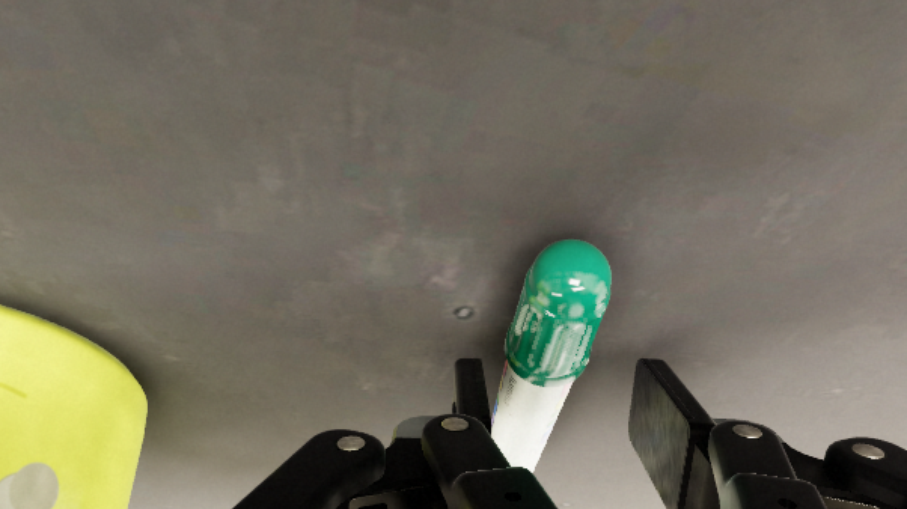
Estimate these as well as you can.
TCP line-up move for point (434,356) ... left by 1.2 in, then up by 0.3 in
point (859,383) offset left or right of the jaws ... right by 3.3 in
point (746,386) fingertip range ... 2.3 in
